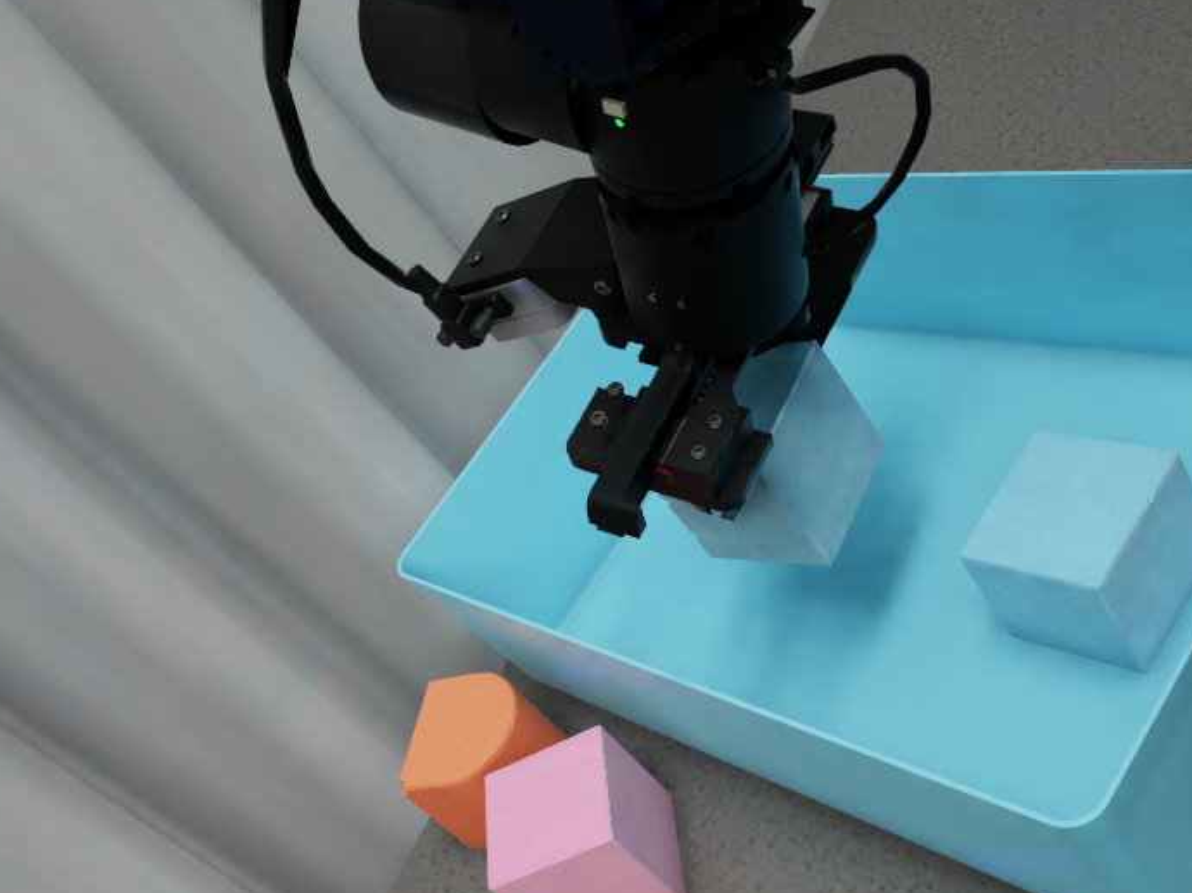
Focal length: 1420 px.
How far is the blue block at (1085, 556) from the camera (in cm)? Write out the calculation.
Physical span ~ 8.3 cm
Endpoints: (1036, 644), (1147, 447)
Apparent span = sqrt((1147 - 1036)**2 + (644 - 447)**2) = 226 px
Distance from the camera = focal length * physical span / apparent span = 1420 * 8.3 / 226 = 52.2 cm
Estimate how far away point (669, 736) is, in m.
0.608
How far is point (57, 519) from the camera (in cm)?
55.7
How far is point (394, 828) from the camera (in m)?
0.682
